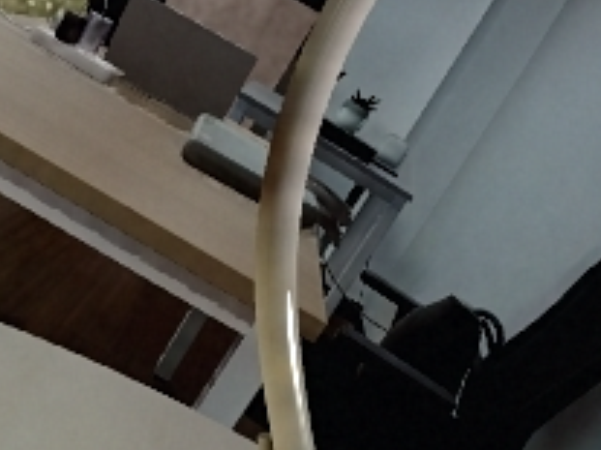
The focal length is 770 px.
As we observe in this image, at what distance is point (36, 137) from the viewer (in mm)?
880

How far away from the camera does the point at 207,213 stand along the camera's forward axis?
1013 mm

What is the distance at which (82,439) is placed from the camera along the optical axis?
426 mm

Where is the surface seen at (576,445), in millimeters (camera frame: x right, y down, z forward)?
(601, 464, 1531)

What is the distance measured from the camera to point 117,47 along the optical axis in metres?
1.600

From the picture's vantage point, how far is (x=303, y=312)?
87.0 cm

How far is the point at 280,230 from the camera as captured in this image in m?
0.151

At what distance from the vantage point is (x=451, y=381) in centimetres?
148.7

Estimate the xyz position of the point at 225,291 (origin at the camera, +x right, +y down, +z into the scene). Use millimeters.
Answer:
(-86, 76, 865)

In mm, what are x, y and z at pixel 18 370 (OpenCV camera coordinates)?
(-176, 89, 451)

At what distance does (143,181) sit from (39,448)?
0.612 m

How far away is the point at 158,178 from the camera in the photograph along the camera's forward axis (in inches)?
40.65

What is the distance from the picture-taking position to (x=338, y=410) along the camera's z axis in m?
1.430
